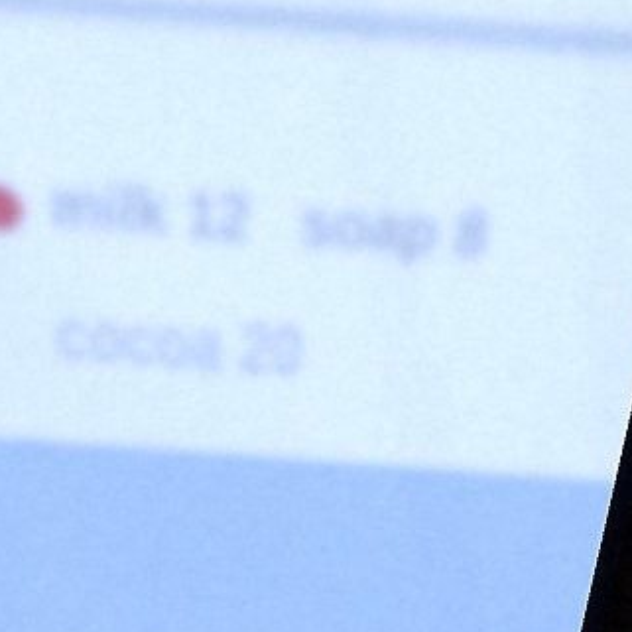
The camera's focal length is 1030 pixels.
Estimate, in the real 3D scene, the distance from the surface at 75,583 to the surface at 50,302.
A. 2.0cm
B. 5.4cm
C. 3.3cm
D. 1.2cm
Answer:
C. 3.3cm
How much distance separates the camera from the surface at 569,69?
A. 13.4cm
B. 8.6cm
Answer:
B. 8.6cm
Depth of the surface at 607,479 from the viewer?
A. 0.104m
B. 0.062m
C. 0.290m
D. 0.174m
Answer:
A. 0.104m
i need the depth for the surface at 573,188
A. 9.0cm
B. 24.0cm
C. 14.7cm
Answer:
A. 9.0cm
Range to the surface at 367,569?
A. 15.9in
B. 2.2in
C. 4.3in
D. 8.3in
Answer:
C. 4.3in
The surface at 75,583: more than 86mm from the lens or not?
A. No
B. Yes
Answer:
B. Yes
